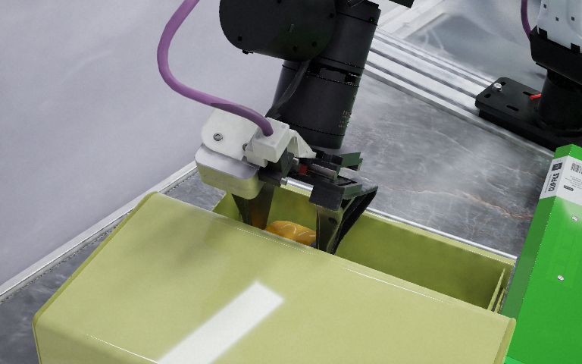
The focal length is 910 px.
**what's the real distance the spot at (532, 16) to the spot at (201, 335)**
88.0 cm

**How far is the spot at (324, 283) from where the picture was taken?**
60.3 cm

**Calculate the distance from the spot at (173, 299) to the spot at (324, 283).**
10.0 cm

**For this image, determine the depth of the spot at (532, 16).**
127.7 cm

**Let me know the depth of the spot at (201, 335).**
56.4 cm

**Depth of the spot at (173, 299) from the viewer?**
58.6 cm

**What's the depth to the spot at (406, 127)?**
106.3 cm

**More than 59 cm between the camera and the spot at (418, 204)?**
Yep

